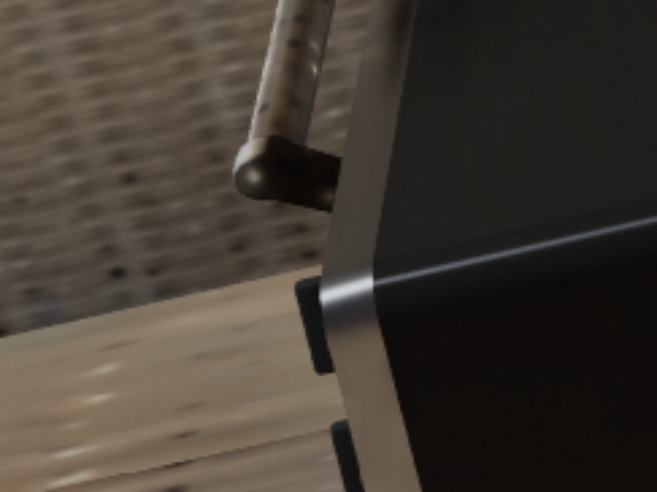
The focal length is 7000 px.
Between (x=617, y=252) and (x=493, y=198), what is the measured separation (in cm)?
5.6

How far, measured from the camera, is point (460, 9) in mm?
2418

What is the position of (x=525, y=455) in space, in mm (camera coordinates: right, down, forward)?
(65, 69, 2297)

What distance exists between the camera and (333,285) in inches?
89.80

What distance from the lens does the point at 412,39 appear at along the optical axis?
241.0 cm

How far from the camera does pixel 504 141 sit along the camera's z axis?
7.627ft

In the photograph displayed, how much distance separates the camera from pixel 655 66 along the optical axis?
7.670 ft

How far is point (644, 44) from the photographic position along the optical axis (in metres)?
2.35

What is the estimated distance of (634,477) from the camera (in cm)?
229.7

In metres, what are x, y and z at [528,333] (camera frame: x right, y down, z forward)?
(0.065, 0.029, 2.273)

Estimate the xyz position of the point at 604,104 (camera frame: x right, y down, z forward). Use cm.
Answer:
(9.2, -4.7, 232.6)

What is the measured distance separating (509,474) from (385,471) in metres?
0.04

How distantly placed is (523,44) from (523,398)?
152 millimetres

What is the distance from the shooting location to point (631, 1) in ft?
7.82

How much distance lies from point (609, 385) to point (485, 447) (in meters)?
0.05

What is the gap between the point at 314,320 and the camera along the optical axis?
7.685 feet

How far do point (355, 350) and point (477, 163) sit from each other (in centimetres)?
8.1
